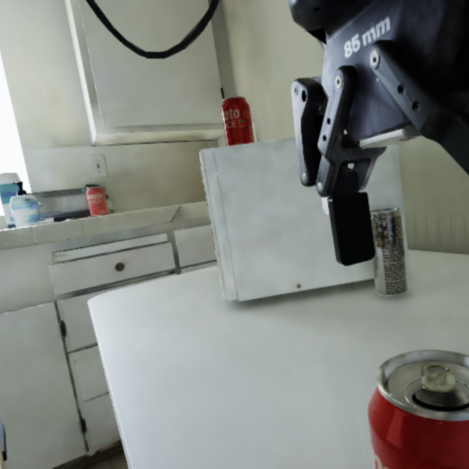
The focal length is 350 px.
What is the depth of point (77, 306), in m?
1.29
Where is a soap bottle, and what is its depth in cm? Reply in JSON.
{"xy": [21, 209], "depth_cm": 133.4}
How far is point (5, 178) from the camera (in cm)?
143.5
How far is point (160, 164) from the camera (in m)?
1.94
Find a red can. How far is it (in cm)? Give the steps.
Pixel: (236, 105)
Edge pixels: (222, 122), (250, 118)
Apparent size = √((250 - 222)² + (122 - 118)²) = 28 px
Real size ≈ 6.3 cm
Depth = focal length × real size / apparent size = 350 × 6.3 / 28 = 78.8 cm
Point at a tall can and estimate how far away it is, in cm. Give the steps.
Pixel: (392, 268)
Edge pixels: (384, 209), (392, 297)
Apparent size = √((392 - 384)² + (297 - 209)²) = 88 px
Real size ≈ 15.7 cm
Depth = focal length × real size / apparent size = 350 × 15.7 / 88 = 62.4 cm
